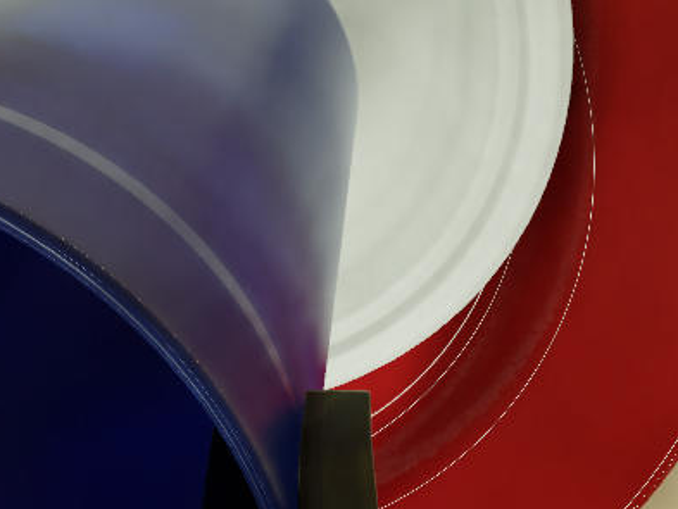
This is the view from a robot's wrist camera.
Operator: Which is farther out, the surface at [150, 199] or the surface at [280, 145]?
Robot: The surface at [280, 145].
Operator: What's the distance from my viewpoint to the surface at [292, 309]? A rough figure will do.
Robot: 6 inches.
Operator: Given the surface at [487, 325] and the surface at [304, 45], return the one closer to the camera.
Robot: The surface at [304, 45].
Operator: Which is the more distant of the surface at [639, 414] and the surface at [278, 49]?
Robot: The surface at [639, 414].
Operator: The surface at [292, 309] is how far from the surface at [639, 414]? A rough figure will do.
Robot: 7 inches.
